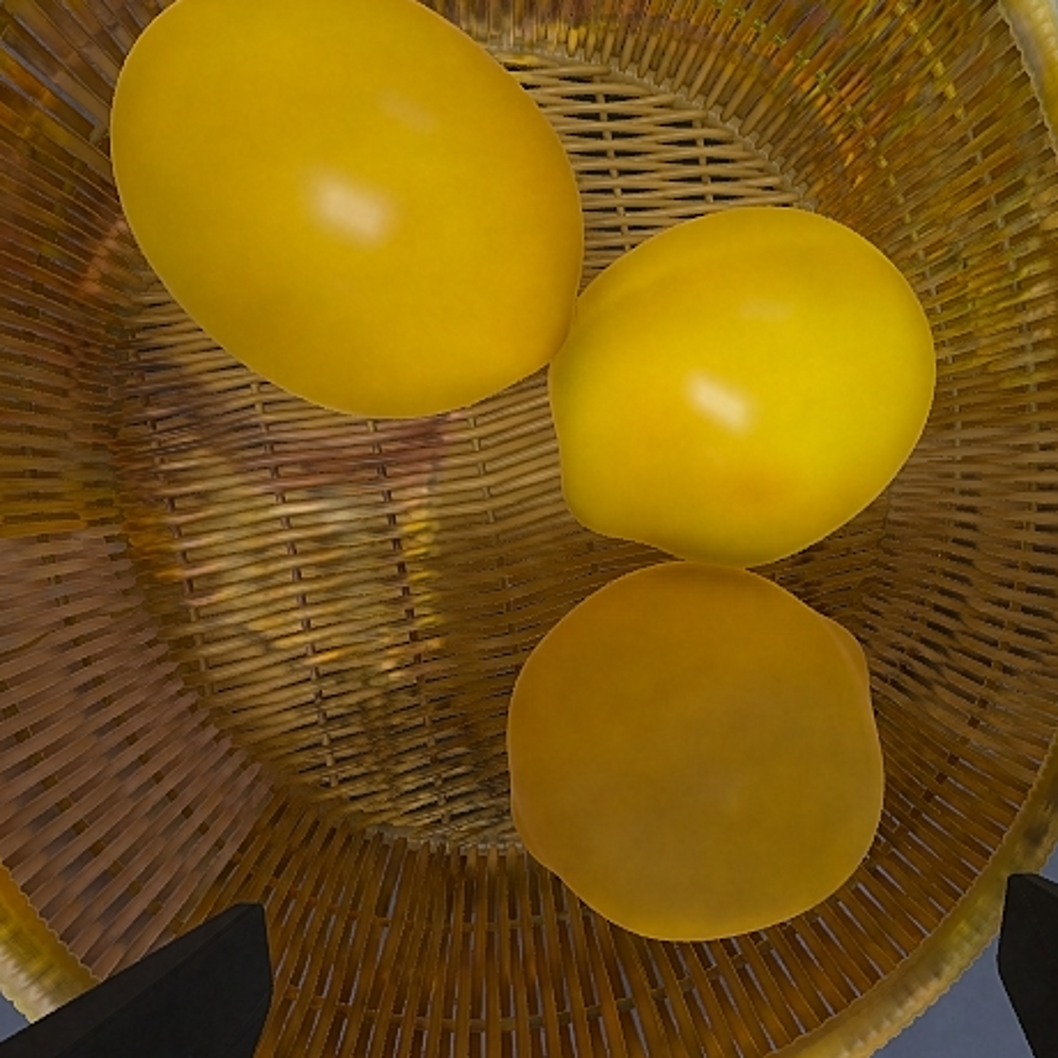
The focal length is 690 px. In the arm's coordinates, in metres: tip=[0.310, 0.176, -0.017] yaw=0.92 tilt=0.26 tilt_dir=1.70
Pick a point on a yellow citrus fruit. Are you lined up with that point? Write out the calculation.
Yellow citrus fruit: at (684, 725)
Spot straight below the gripper: (583, 789)
Offset right in the image ≈ 0.017 m
Offset up in the image ≈ 0.013 m
Image right, in the arm's axes = (cos(yaw), sin(yaw)) = (cos(0.92), sin(0.92)) = (0.606, 0.796)
Image up, in the arm's axes = (-sin(yaw), cos(yaw)) = (-0.796, 0.606)
Move = offset right * image right + offset up * image up = 0.017 * (0.606, 0.796) + 0.013 * (-0.796, 0.606) = (0.000, 0.021) m
Target = tip + move = (0.310, 0.176) + (0.000, 0.021) = (0.310, 0.197) m
Distance to move = sqrt(0.000^2 + 0.021^2) = 0.021 m
Lined up (within 0.02 m)? 0.021 >= 0.02, so no
